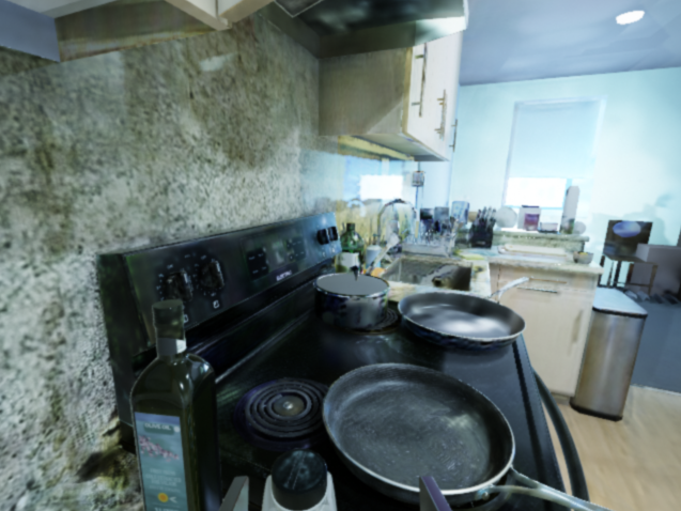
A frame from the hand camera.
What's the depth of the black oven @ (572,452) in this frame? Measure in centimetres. 61.7 centimetres
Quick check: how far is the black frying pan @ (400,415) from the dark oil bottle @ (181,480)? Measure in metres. 0.340 metres
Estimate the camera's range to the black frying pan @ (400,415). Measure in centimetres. 56.7 centimetres
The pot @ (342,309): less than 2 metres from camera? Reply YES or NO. YES
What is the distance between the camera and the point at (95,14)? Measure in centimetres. 38.6 centimetres
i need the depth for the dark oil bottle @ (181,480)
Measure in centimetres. 37.4 centimetres
